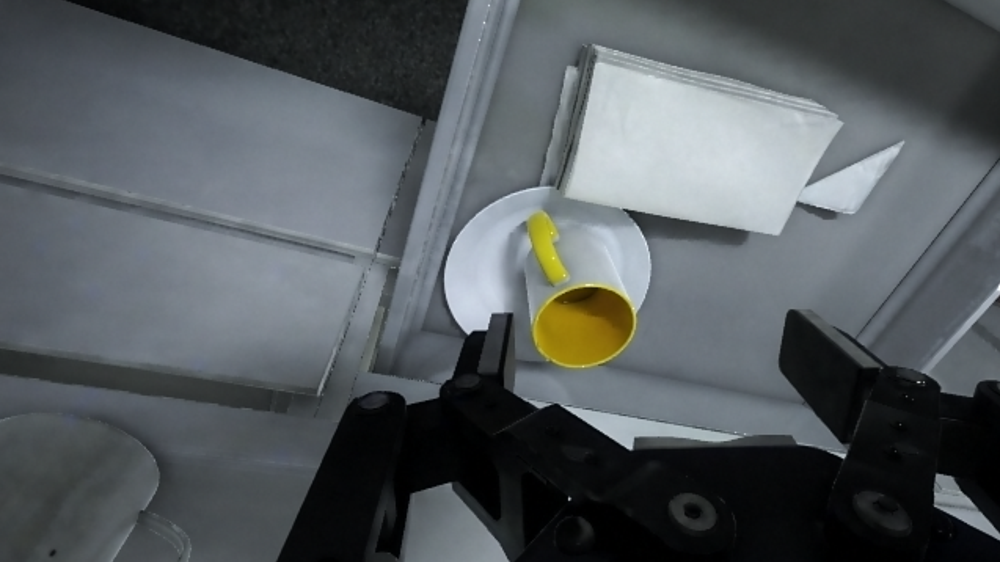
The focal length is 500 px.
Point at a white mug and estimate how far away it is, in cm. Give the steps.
Pixel: (591, 328)
Edges: (572, 227), (588, 366)
Size in pixels = √((588 − 572)² + (366 − 227)²) = 140 px
Real size ≈ 12.1 cm
Distance = focal length × real size ÷ size in pixels = 500 × 12.1 ÷ 140 = 43.2 cm
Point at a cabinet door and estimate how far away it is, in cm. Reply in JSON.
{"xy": [94, 120], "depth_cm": 51.5}
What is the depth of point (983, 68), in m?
0.429
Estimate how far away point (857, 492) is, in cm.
7.1
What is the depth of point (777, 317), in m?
0.544
